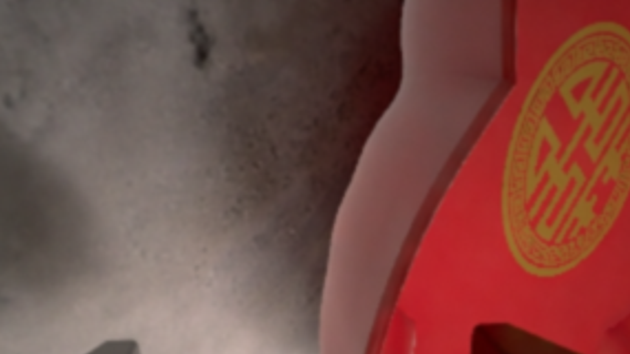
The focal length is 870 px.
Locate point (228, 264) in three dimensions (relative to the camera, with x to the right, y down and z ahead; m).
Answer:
(-0.015, 0.015, 0.147)

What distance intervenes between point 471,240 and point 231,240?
6.6 cm

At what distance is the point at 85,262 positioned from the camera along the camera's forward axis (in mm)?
126

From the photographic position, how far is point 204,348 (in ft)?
0.483

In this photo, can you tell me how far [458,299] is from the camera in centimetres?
19.4

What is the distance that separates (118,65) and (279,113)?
0.108ft

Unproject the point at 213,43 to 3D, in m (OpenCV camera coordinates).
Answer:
(-0.016, -0.020, 0.134)

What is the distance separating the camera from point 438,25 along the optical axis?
11.4cm

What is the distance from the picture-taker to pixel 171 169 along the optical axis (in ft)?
0.439

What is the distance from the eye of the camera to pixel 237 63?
139 mm

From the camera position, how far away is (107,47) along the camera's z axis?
121 mm

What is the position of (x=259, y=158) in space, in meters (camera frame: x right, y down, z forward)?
(-0.009, -0.003, 0.146)

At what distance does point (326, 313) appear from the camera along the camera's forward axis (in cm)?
12.0

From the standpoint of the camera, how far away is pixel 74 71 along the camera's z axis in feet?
0.389

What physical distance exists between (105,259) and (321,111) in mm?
48
